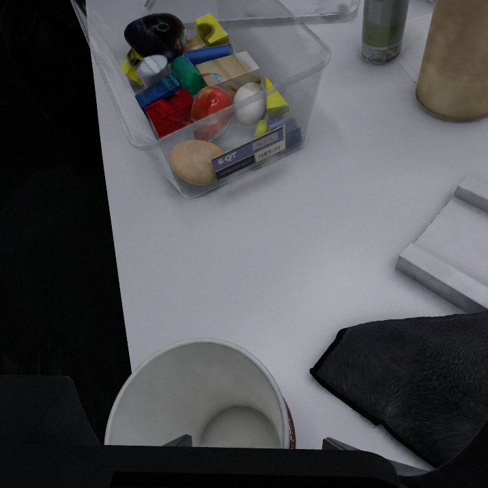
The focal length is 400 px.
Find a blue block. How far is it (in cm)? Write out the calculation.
Pixel: (145, 99)
Edge pixels: (142, 109), (180, 85)
Size in pixels = sqrt((180 - 142)^2 + (109 - 85)^2) = 45 px
True size ≈ 5.6 cm
Depth = focal length * true size / size in pixels = 400 * 5.6 / 45 = 49.8 cm
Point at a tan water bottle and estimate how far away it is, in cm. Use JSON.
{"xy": [458, 72], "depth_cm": 38.9}
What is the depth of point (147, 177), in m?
0.48
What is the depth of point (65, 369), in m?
1.20
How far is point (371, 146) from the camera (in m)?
0.44
